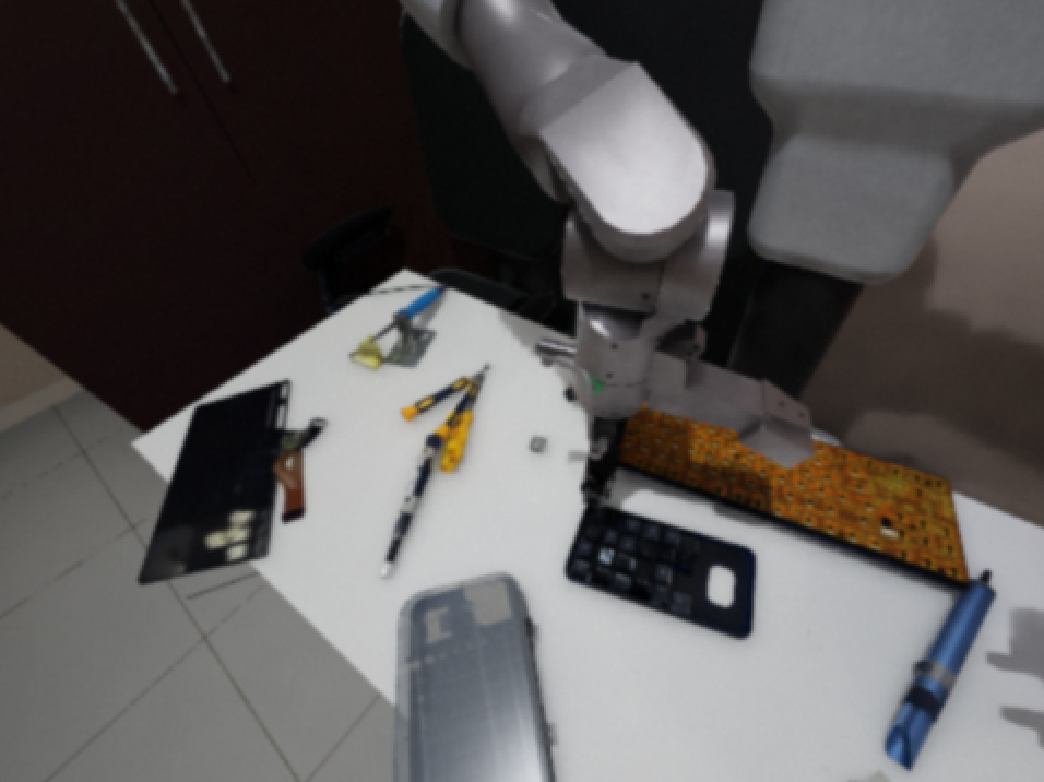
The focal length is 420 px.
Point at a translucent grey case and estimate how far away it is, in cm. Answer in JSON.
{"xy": [444, 728], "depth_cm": 29.7}
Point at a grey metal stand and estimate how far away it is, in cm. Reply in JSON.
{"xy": [402, 354], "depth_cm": 62.0}
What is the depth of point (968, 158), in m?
0.371
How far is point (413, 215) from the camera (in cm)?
138.0
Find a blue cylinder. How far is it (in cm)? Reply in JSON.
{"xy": [920, 706], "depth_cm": 31.6}
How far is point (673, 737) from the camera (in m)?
0.324
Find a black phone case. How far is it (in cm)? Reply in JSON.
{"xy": [737, 614], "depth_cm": 37.6}
